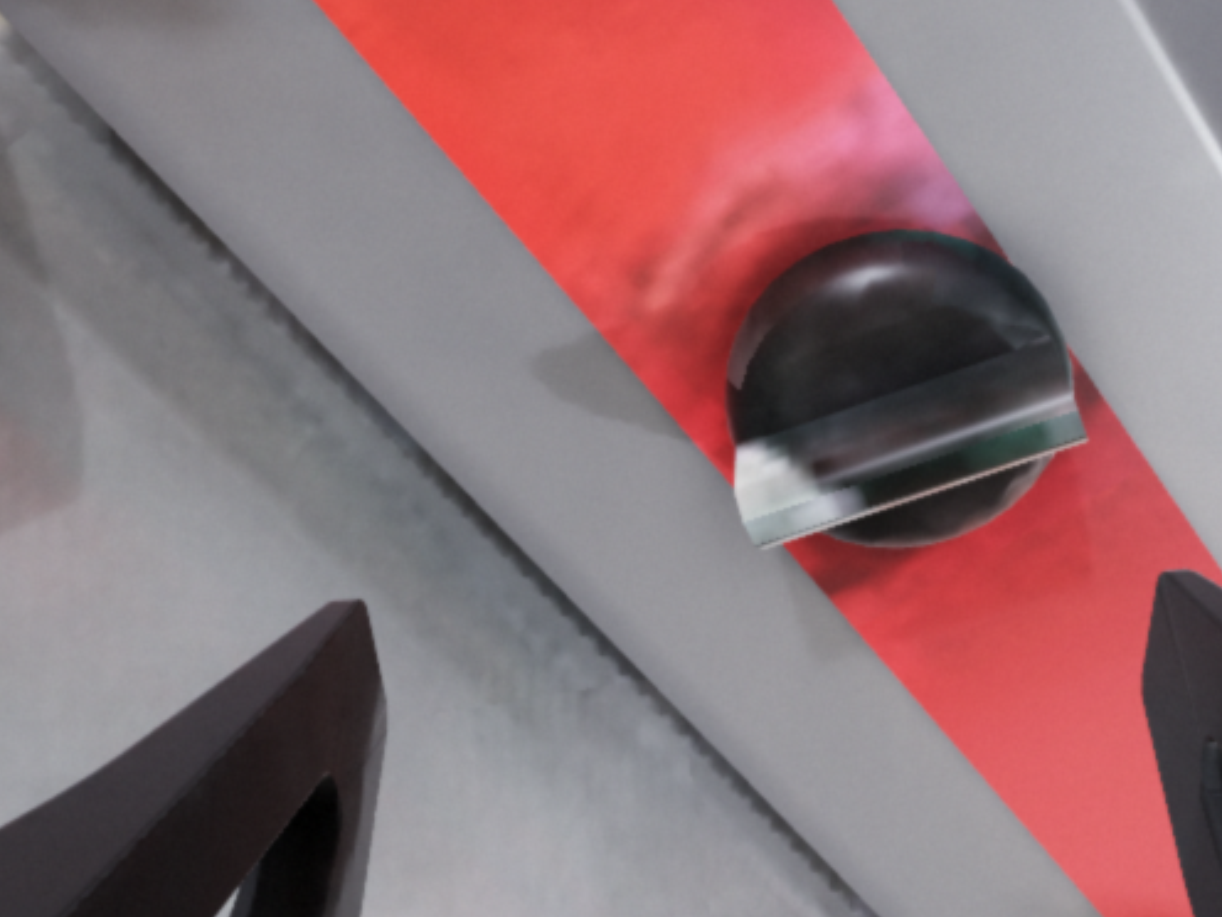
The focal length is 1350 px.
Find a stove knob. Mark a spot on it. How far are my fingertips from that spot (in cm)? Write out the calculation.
Where the fingertips would meet: at (765, 640), depth ≈ 11.8 cm
Stove knob: at (885, 437), depth ≈ 17.5 cm
Forward = object depth - fingertip depth = 17.5 - 11.8 = 5.7 cm
Right of the fingertips ≈ 1.6 cm
Down from the fingertips ≈ -1.4 cm
Distance = √(forward² + right² + down²) = √(5.7² + 1.6² + (-1.4)²) = 6.1 cm
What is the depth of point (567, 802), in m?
0.231
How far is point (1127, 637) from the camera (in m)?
0.215
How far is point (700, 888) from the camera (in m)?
0.247
